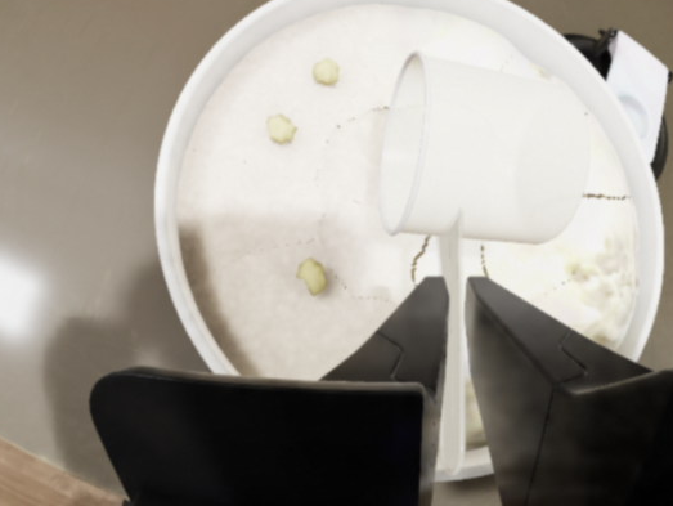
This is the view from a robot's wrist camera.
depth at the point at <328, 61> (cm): 15.1
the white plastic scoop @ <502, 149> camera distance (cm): 10.2
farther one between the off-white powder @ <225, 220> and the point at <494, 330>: off-white powder @ <225, 220>
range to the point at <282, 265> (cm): 14.1
